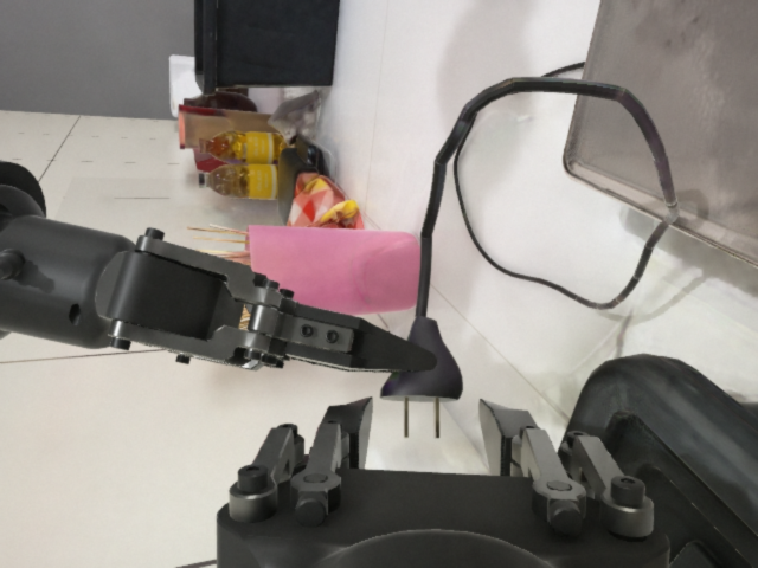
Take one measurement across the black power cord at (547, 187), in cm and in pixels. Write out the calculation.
Actual size ≈ 9.7 cm
Edges: (430, 192), (672, 182)
Apparent size = √((672 - 430)² + (192 - 182)²) = 242 px
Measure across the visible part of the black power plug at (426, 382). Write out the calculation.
Actual size ≈ 2.6 cm
Edges: (403, 371), (459, 398)
Apparent size = √((459 - 403)² + (398 - 371)²) = 62 px
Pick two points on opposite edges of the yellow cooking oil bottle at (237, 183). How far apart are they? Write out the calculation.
Actual size ≈ 8.3 cm
Edges: (237, 198), (238, 163)
Apparent size = √((238 - 237)² + (198 - 163)²) = 35 px
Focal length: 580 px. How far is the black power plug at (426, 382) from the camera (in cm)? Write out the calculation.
Depth = focal length · actual size / apparent size = 580 · 2.6 / 62 = 24.3 cm
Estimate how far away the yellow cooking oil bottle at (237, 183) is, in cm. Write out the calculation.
Depth = focal length · actual size / apparent size = 580 · 8.3 / 35 = 137.5 cm
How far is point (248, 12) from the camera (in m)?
1.05
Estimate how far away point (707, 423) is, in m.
0.22
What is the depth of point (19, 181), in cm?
24.9
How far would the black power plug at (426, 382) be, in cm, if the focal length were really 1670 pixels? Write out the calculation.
Depth = focal length · actual size / apparent size = 1670 · 2.6 / 62 = 70.0 cm
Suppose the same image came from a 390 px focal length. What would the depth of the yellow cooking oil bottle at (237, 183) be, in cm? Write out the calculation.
Depth = focal length · actual size / apparent size = 390 · 8.3 / 35 = 92.5 cm
